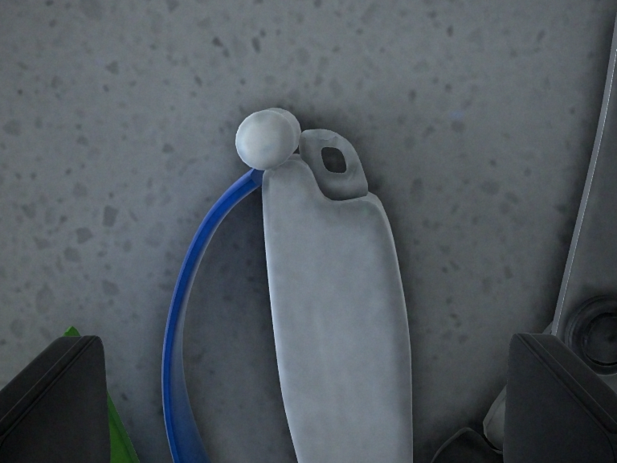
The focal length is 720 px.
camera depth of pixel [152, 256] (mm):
179
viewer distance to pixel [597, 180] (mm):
164
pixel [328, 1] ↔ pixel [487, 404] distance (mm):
108
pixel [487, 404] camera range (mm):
185
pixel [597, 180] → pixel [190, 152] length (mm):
95
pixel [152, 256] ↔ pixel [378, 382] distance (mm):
64
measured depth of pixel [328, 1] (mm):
167
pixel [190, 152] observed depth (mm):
174
